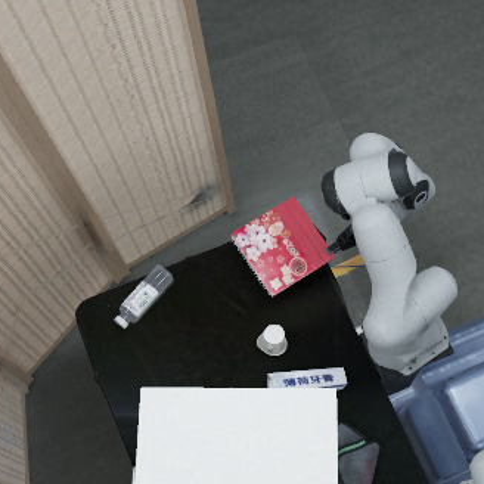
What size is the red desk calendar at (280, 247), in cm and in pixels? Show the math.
Physical span ≈ 21.1 cm
Edges: (249, 267), (314, 226)
Span in pixels = sqrt((314 - 249)^2 + (267 - 226)^2) = 77 px
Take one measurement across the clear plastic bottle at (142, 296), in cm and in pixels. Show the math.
Physical span ≈ 17.7 cm
Edges: (123, 318), (166, 270)
Span in pixels = sqrt((166 - 123)^2 + (318 - 270)^2) = 64 px
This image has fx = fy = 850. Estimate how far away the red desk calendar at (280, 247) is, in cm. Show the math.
Depth = focal length * physical span / span in pixels = 850 * 21.1 / 77 = 232.9 cm
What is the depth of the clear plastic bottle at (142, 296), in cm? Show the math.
Depth = focal length * physical span / span in pixels = 850 * 17.7 / 64 = 235.1 cm
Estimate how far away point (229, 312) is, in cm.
236.8
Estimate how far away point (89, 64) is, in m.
2.020
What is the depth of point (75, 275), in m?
2.821
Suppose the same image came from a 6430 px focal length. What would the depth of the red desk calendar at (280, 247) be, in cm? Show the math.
Depth = focal length * physical span / span in pixels = 6430 * 21.1 / 77 = 1762.0 cm
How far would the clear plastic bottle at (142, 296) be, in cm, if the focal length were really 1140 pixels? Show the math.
Depth = focal length * physical span / span in pixels = 1140 * 17.7 / 64 = 315.3 cm
